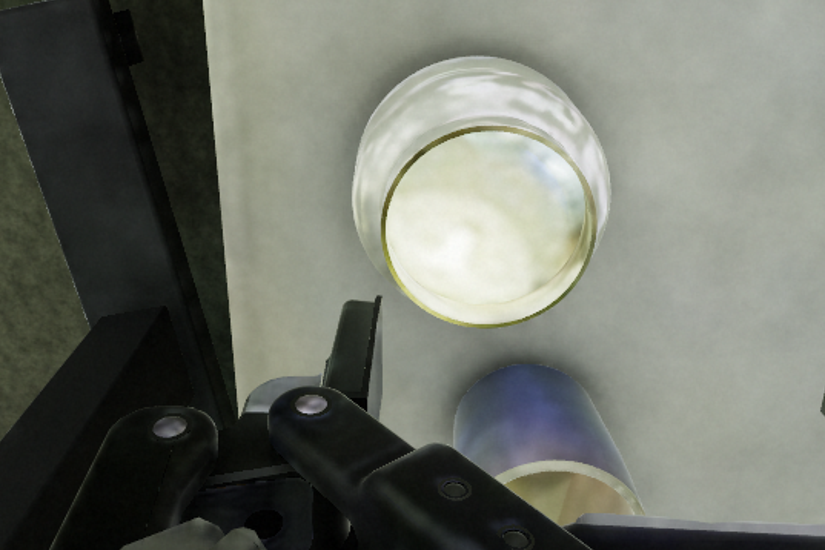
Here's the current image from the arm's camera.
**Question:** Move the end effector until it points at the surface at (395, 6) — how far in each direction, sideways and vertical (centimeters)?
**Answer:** Left 4.6 centimetres and up 5.5 centimetres.

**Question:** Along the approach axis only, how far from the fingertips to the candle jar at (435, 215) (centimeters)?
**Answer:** 6.9 centimetres.

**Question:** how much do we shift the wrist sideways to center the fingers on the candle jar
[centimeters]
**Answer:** Left 3.2 centimetres.

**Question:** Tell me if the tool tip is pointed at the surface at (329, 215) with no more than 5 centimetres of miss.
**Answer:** No.

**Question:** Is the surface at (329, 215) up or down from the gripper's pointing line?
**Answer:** Down.

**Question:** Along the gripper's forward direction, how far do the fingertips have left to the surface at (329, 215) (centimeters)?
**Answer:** 11.5 centimetres.

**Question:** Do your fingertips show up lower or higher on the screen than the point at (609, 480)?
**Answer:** Higher.

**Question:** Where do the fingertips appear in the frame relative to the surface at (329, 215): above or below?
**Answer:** Below.

